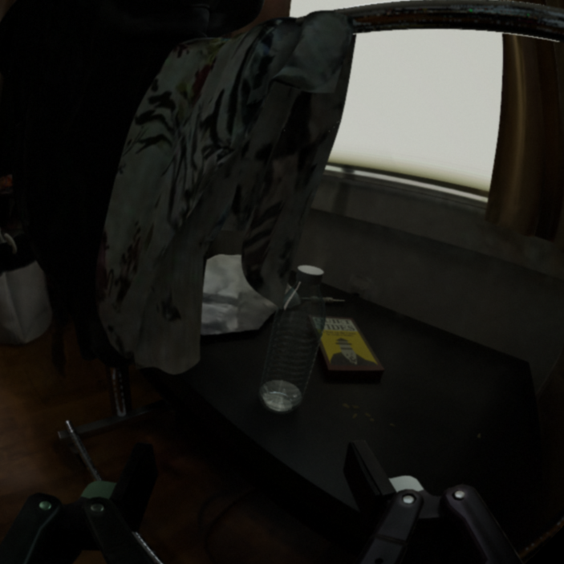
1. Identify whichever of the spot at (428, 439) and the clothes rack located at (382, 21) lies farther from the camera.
the spot at (428, 439)
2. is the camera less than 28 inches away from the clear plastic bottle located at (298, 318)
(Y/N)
Y
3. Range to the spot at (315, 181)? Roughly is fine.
approximately 9 inches
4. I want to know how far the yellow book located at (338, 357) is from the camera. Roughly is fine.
approximately 20 inches
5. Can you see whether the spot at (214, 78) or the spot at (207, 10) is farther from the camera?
the spot at (207, 10)
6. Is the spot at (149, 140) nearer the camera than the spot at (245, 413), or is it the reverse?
the spot at (149, 140)
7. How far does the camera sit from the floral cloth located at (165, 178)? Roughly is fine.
approximately 9 inches
